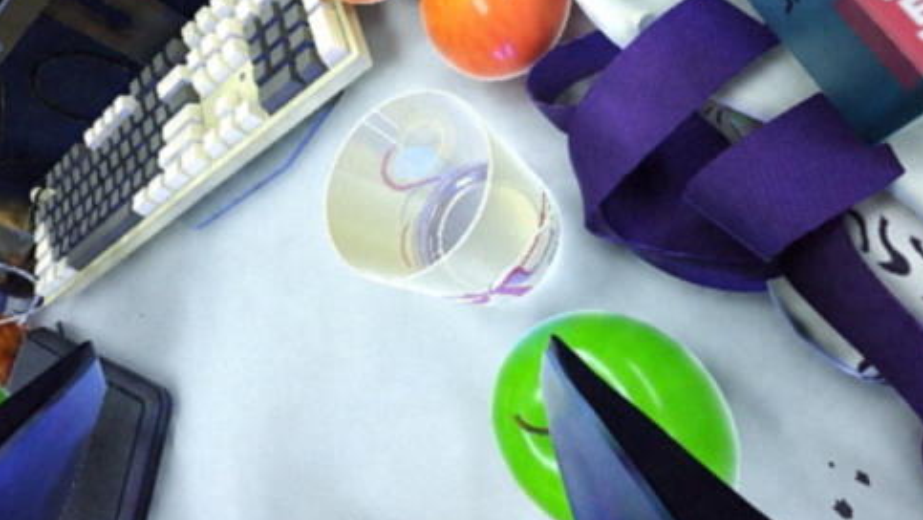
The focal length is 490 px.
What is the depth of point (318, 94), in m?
0.323
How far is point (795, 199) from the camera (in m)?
0.142
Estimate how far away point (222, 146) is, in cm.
35.8
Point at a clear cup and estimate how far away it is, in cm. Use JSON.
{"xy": [429, 205], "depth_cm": 27.3}
